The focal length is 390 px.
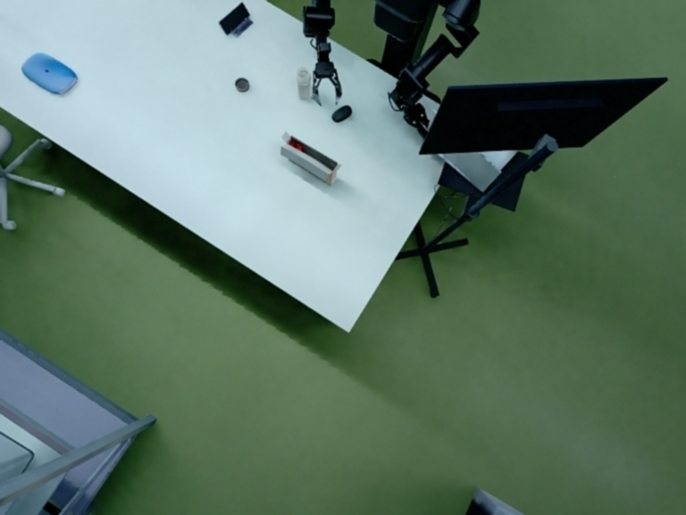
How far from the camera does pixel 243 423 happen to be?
2.304 meters

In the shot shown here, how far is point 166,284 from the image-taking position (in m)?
2.437

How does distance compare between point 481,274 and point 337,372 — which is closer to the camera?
point 337,372

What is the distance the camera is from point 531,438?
237.5 cm

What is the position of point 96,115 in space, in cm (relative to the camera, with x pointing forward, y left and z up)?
(183.4, 117.0, 67.1)

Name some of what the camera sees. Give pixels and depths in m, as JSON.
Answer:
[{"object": "red coffee carton", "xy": [314, 162], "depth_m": 1.667}, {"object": "whitish cylindrical container", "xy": [302, 93], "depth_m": 1.845}, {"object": "black phone", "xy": [238, 20], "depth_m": 1.938}]

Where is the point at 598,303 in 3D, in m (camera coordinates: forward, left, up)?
(2.563, -1.694, -0.305)

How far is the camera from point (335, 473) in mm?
2278

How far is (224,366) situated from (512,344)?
71.38 inches

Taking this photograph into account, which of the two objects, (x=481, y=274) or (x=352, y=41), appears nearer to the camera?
(x=481, y=274)

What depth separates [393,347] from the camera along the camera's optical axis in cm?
243.6

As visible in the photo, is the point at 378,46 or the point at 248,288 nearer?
the point at 248,288

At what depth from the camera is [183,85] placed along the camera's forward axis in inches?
74.36

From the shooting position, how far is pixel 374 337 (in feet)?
8.012

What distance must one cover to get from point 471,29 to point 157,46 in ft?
4.877

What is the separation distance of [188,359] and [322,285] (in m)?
1.160

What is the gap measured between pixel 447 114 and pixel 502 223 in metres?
1.645

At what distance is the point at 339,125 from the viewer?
6.206ft
